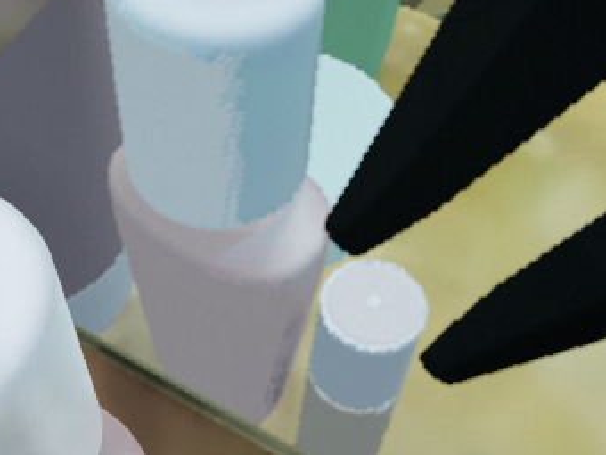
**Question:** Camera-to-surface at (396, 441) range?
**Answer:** 0.112 m

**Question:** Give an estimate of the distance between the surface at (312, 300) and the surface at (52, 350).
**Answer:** 0.030 m

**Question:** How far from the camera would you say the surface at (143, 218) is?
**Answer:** 0.103 m

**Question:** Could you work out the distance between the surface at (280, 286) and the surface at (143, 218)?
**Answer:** 0.019 m

